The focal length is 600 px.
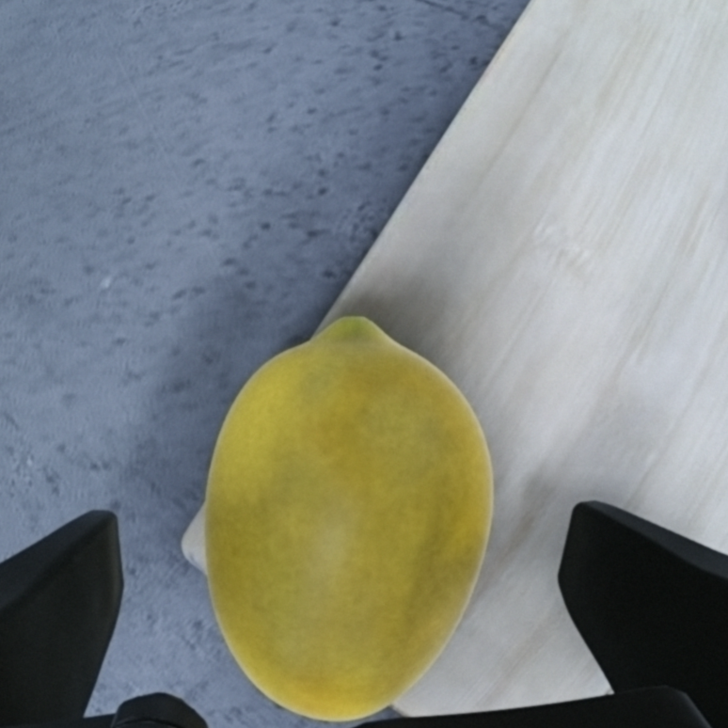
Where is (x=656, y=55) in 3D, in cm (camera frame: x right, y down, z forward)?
(9.6, -9.8, 16.1)

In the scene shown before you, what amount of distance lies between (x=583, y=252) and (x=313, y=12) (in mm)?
140

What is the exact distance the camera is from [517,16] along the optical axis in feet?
0.63

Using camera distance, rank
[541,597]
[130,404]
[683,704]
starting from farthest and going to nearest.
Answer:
[130,404]
[541,597]
[683,704]

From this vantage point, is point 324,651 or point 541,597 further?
point 541,597

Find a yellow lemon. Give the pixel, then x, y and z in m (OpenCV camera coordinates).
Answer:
(396, 483), at (0.006, 0.020, 0.099)

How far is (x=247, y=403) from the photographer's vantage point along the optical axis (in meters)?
0.11

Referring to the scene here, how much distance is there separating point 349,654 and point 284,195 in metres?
0.15

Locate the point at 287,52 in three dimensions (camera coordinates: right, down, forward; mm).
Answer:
(-26, -118, 206)

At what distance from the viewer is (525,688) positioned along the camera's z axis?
144mm

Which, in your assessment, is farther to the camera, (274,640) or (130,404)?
(130,404)

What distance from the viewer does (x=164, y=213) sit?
205 mm

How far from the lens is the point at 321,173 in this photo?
7.71 inches

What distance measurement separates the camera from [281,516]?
0.317 ft

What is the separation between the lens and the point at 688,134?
0.513 ft

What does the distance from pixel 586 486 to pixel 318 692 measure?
8.8 centimetres

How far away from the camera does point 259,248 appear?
0.20m

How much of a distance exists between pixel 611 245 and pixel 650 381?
0.04 m
